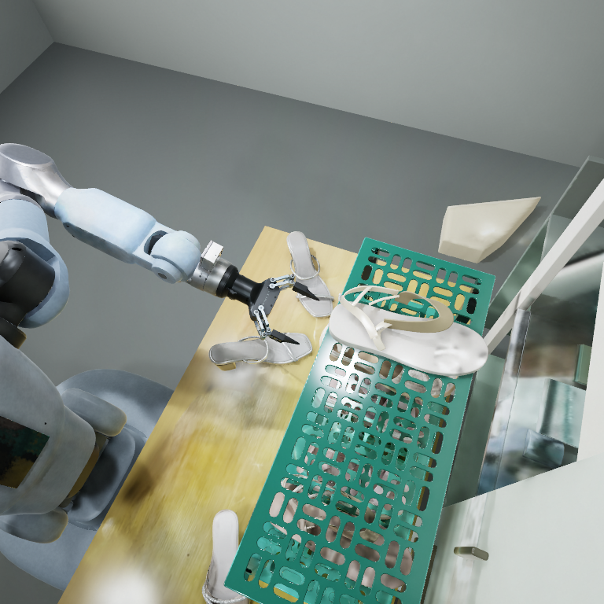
What is the distance between the camera and the green shoe rack at (264, 543)? Don't use digits. Answer: seven hundred ninety-six millimetres
what is distance of the grey heeled sandal at (228, 359) to the camera
Don't use digits. Answer: one thousand one hundred sixty-seven millimetres
I need to know which is nearer the camera, the point at (78, 421) or the point at (440, 111). Answer: the point at (78, 421)
